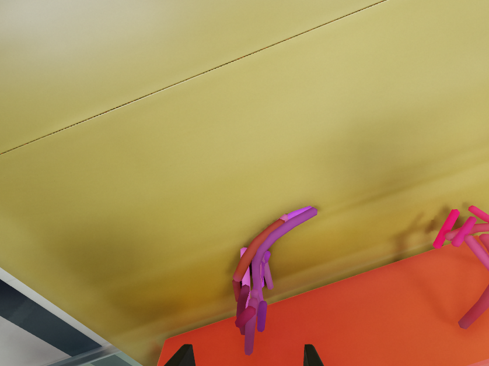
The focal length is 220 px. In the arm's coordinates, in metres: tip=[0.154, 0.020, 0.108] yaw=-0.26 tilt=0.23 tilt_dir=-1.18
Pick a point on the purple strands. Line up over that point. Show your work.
Purple strands: pixel (278, 228)
Going straight down, the gripper lands at: (248, 316)
Gap right in the picture ≈ 0.018 m
Gap up in the picture ≈ 0.025 m
Picture right, in the arm's axes = (cos(yaw), sin(yaw)) = (cos(-0.26), sin(-0.26)) = (0.966, -0.257)
Picture up, in the arm's axes = (-sin(yaw), cos(yaw)) = (0.257, 0.966)
Move = gap right × picture right + gap up × picture up = 0.018 × (0.966, -0.257) + 0.025 × (0.257, 0.966) = (0.024, 0.020) m
Target = tip + move = (0.154, 0.020) + (0.024, 0.020) = (0.178, 0.040) m
Distance to move = √(0.024² + 0.020²) = 0.031 m
Lined up already (within 0.02 m)? 0.031 ≥ 0.02, so no
